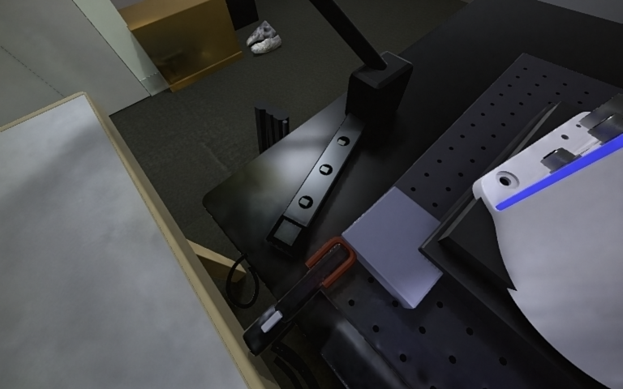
depth reading for the long grey bar @ x=298, y=218 - 21.6 cm
viewer distance to point x=162, y=145 - 126.5 cm
depth to point x=198, y=109 - 140.0 cm
excess range of point x=510, y=34 relative to point x=107, y=375 - 22.4 cm
distant one of point x=470, y=285, point x=53, y=232 - Point x=53, y=232
